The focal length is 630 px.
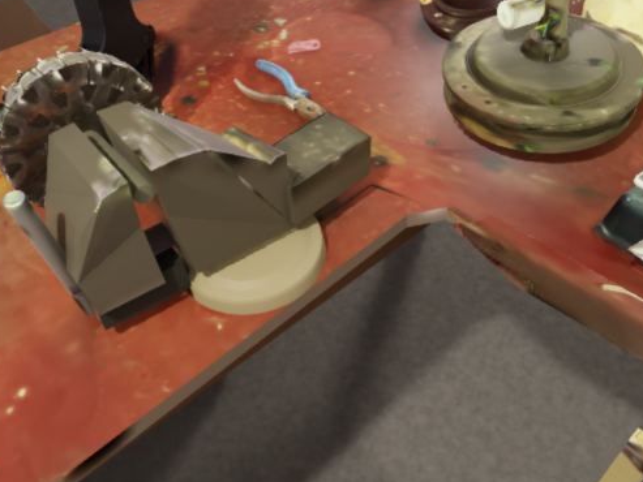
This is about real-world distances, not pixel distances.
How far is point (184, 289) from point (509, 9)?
41.3 cm

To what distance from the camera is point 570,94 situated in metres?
0.596

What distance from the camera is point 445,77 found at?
25.77 inches

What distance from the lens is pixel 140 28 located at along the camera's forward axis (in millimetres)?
591

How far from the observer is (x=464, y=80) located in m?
0.645

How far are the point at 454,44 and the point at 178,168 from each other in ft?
1.286

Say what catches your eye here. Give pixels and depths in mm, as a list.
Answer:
- blue handled pliers (298, 94): 726 mm

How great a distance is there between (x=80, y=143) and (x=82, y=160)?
0.017 meters

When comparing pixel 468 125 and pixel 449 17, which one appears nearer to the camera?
pixel 468 125

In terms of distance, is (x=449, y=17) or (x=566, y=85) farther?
(x=449, y=17)

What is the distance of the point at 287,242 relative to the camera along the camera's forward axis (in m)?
0.559

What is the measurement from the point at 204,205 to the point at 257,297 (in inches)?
3.78

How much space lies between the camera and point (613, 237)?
565 millimetres

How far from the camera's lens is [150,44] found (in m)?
0.610

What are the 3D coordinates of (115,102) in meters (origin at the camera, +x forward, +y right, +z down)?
(0.485, -0.156, -0.105)

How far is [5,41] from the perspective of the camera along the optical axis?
4.745ft

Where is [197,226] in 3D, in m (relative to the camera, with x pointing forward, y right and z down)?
(0.490, -0.095, -0.012)

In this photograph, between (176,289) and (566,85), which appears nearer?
(176,289)
